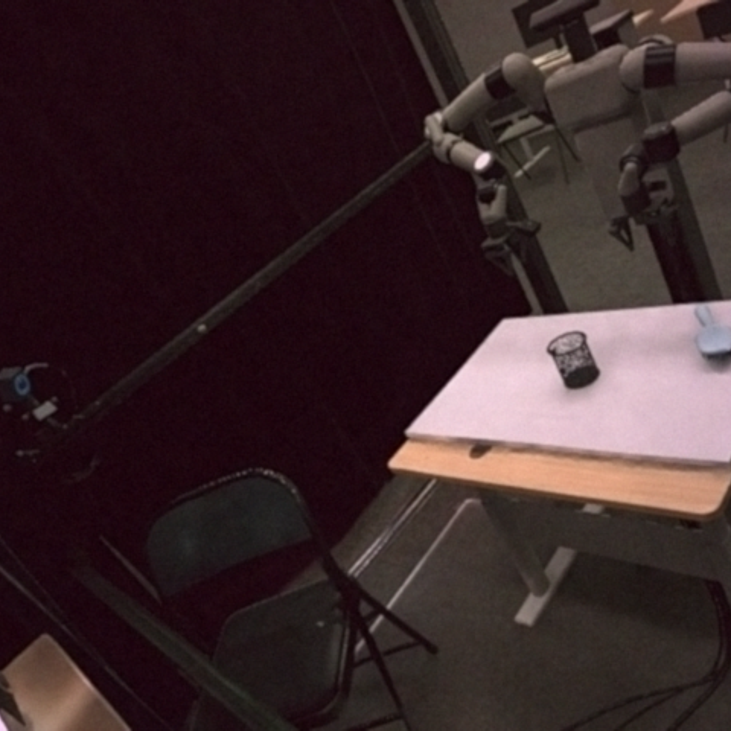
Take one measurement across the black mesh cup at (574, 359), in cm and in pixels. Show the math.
Real size ≈ 13.0 cm
Opposite edges: (562, 334), (587, 386)
Size in pixels = √((587 − 562)² + (386 − 334)²) = 58 px
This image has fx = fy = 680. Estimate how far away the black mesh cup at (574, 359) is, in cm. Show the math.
Depth = focal length × real size / size in pixels = 680 × 13.0 / 58 = 152.4 cm
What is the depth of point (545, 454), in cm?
140.5
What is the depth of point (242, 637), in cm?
169.3
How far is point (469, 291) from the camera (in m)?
2.98
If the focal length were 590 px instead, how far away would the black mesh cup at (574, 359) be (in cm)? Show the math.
Depth = focal length × real size / size in pixels = 590 × 13.0 / 58 = 132.2 cm
